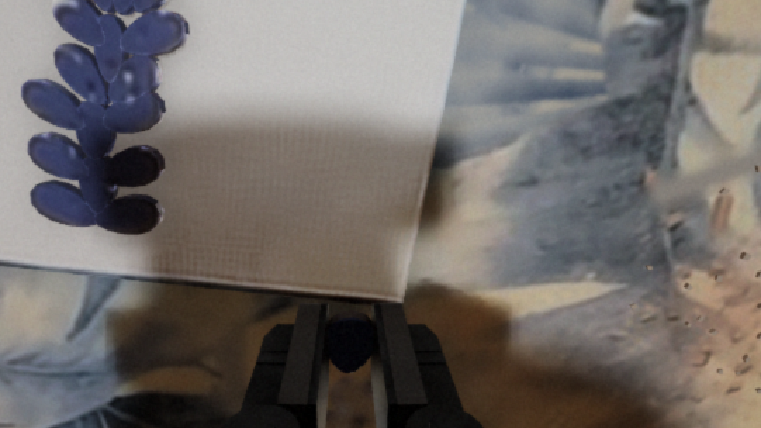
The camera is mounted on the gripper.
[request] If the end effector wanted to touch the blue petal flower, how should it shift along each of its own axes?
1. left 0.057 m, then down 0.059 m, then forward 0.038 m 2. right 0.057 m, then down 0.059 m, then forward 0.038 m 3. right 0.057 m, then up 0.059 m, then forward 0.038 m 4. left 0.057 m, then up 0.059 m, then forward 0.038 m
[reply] 4
